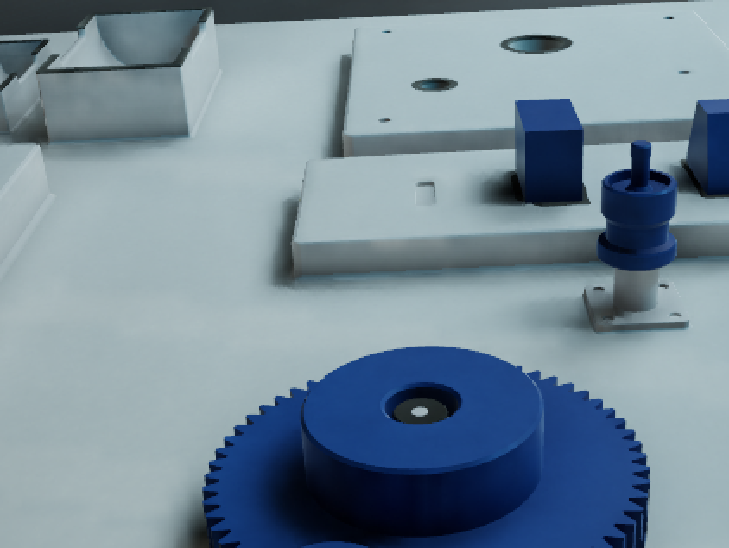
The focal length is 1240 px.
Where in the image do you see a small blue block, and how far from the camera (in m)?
(721, 140), 0.260 m

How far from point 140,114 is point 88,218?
5.6 cm

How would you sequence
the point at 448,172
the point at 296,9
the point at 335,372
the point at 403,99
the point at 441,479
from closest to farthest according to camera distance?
the point at 441,479, the point at 335,372, the point at 448,172, the point at 403,99, the point at 296,9

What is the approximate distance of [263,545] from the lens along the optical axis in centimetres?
16.1

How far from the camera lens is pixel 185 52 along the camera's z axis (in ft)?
1.135

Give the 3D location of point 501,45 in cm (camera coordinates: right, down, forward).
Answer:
(4.2, -6.9, 37.8)

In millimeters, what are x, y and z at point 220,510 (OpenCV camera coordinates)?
(-20, 32, 168)

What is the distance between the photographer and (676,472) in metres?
0.186

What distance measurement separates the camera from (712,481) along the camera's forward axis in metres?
0.183

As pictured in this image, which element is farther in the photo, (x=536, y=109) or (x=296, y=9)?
(x=296, y=9)

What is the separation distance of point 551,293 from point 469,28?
0.176 metres

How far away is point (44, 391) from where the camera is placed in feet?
0.725

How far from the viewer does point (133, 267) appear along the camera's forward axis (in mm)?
268

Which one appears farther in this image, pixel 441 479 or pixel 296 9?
pixel 296 9

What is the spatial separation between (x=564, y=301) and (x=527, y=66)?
5.25 inches

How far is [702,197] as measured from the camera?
260 millimetres

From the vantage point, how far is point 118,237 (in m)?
0.283

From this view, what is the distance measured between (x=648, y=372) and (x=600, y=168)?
78 mm
